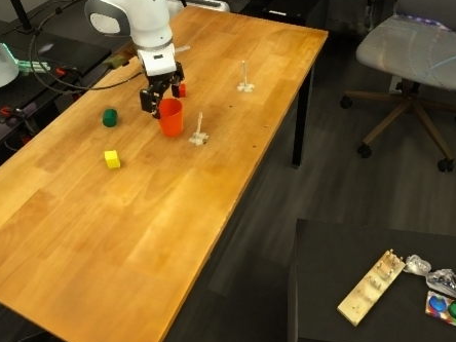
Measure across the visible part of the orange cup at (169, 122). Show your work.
True size ≈ 10.6 cm
Opposite edges: (169, 97), (169, 137)
Apparent size = 137 − 97 = 40 px
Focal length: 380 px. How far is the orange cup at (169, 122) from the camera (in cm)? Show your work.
Depth = focal length × true size / apparent size = 380 × 10.6 / 40 = 100.7 cm
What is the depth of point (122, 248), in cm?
79.3
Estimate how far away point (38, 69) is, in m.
1.292
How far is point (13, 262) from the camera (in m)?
0.778
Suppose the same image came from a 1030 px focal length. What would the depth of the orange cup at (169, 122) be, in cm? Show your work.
Depth = focal length × true size / apparent size = 1030 × 10.6 / 40 = 272.9 cm
